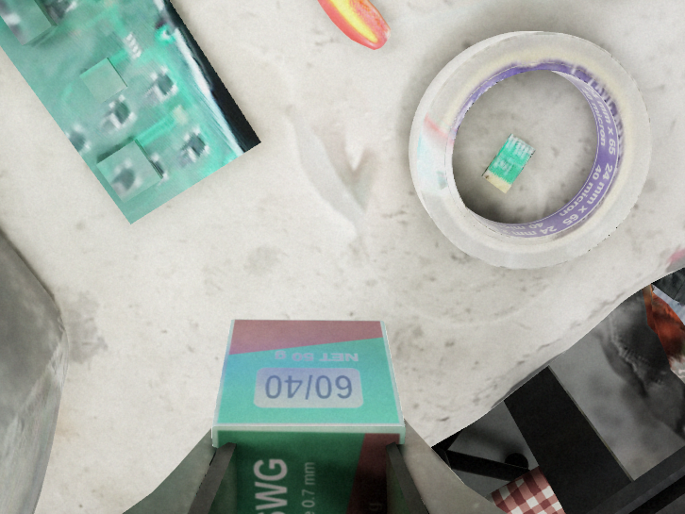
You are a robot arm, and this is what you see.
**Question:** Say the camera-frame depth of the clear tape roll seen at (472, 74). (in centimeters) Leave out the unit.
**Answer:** 32.3

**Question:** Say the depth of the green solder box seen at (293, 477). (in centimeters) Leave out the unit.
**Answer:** 12.7

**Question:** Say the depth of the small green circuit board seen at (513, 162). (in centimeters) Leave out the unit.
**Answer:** 35.9

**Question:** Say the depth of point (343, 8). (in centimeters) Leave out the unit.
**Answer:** 32.9

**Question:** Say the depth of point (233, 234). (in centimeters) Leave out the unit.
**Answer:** 36.4

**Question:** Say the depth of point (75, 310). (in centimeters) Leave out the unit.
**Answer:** 37.0

